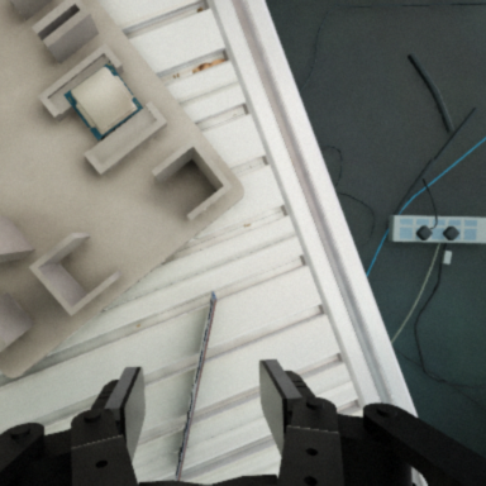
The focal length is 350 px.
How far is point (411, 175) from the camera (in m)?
1.078
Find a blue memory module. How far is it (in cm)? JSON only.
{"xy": [189, 420], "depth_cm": 23.6}
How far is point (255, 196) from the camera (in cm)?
25.8
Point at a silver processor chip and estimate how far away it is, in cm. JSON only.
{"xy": [109, 100], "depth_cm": 23.0}
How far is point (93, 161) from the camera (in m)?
0.233
